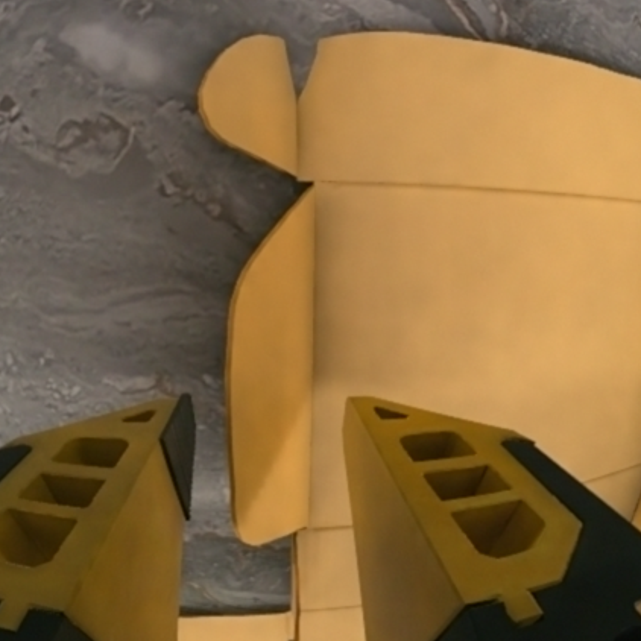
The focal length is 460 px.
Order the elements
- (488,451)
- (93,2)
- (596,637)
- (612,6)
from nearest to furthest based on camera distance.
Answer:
(596,637) < (488,451) < (93,2) < (612,6)

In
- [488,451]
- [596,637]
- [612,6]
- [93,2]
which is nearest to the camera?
[596,637]

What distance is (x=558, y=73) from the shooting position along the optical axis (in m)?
0.10

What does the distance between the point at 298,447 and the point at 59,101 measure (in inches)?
4.41

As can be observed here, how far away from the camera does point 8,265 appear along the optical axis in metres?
0.10

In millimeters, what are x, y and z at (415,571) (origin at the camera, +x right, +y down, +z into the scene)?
(12, 32, 51)

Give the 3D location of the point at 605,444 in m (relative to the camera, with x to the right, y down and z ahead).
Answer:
(0.105, 0.048, 0.144)

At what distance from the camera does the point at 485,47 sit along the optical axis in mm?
100

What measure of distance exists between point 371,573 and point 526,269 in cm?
9.2

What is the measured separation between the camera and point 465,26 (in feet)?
0.36

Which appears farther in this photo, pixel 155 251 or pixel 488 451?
pixel 155 251

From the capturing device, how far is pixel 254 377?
0.303 feet

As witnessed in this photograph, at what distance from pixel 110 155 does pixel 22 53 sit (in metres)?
0.04

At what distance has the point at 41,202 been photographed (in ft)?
0.34

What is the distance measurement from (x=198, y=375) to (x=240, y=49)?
83 mm

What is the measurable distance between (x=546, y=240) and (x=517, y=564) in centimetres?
10.4

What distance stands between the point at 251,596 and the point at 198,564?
0.02 meters

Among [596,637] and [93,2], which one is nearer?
[596,637]

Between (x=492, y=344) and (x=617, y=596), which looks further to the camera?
(x=492, y=344)

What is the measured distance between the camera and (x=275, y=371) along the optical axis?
10.1 cm

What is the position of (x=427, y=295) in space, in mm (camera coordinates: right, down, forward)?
(29, -6, 120)

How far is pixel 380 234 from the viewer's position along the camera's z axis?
0.11m

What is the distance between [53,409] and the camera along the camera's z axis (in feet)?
0.38
